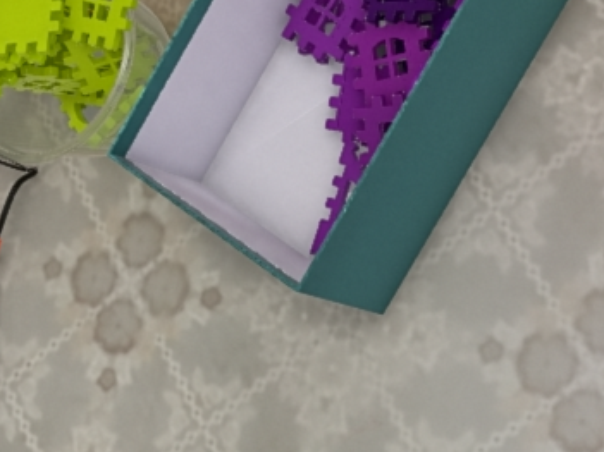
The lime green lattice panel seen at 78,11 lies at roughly 117.9 centimeters from the camera.
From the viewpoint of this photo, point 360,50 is 114.8 centimeters away.
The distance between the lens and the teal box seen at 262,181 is 119.5 centimeters.
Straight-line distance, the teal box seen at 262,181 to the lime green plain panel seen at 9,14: 19.0 centimeters.
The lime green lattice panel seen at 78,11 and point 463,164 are 26.1 centimeters apart.
